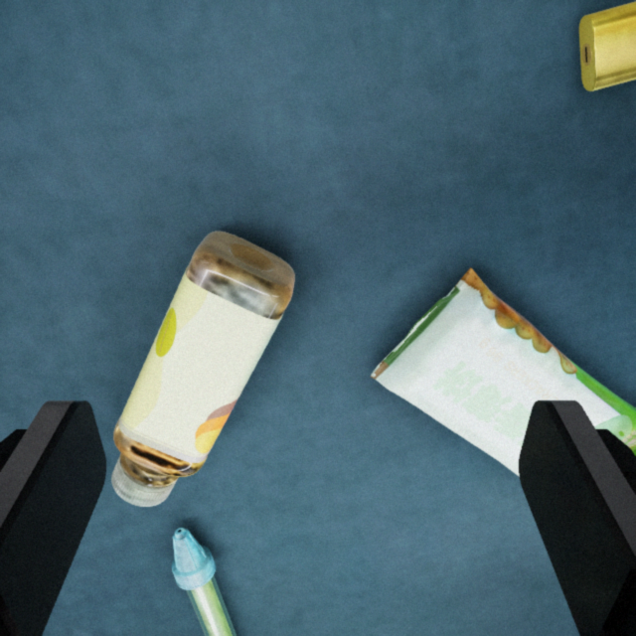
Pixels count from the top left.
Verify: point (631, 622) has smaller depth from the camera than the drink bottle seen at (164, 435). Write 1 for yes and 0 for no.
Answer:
1
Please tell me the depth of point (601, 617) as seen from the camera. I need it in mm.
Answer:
82 millimeters
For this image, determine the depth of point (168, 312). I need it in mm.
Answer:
307 millimeters
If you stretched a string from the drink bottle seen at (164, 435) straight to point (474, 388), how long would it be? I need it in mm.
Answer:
194 millimeters
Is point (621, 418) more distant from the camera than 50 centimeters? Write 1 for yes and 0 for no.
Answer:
0
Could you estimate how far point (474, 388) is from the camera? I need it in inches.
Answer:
14.0 inches
